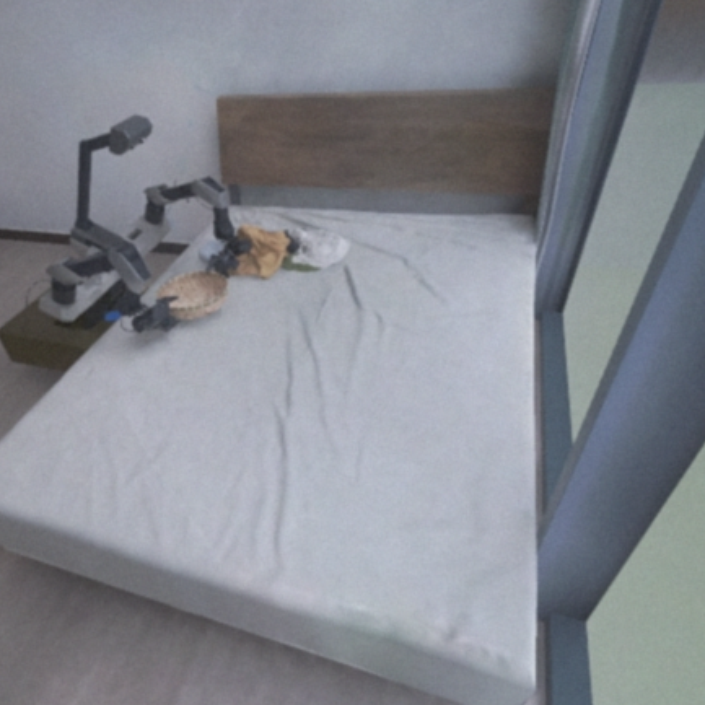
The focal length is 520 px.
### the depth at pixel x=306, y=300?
It's about 6.5 feet away.

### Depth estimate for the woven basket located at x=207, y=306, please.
Depth: 6.0 feet.

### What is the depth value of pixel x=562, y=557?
Looks like 4.2 feet.

